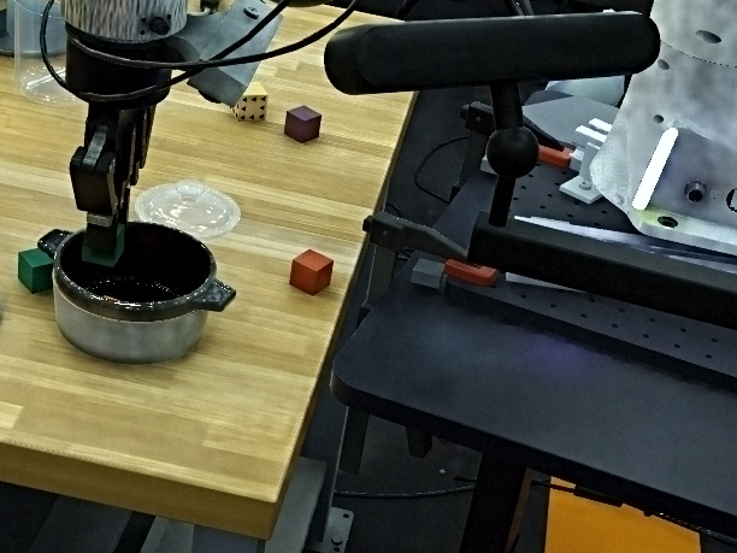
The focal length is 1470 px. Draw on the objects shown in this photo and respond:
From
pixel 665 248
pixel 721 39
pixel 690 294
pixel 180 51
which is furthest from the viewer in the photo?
pixel 665 248

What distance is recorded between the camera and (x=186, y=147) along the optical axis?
1.430 metres

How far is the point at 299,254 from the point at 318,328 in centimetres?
11.3

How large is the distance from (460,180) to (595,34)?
0.726m

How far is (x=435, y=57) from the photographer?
0.666 meters

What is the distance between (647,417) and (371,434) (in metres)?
1.239

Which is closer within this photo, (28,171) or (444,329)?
(444,329)

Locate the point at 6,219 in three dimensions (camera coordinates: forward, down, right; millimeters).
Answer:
(1270, -49, -311)

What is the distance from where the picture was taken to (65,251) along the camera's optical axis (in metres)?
1.145

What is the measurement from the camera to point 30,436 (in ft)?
3.387

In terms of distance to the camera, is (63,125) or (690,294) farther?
(63,125)

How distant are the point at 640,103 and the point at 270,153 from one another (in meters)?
0.412

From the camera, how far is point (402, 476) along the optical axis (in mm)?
2224

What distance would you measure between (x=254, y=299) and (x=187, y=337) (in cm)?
10.7

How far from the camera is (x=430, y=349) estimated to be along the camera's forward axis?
3.683ft

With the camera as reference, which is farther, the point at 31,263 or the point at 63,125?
the point at 63,125

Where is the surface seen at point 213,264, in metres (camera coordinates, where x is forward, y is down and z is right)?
(1.148, -0.009, -0.120)

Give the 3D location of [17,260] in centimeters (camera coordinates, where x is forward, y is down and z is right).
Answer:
(121.8, -1.3, -28.9)

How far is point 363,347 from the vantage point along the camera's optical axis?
1.113 meters

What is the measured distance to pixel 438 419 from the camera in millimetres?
1055

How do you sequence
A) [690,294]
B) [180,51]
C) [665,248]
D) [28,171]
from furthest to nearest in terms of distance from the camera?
[28,171]
[665,248]
[180,51]
[690,294]

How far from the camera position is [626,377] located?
112.6 centimetres

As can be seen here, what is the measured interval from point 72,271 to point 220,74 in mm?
261
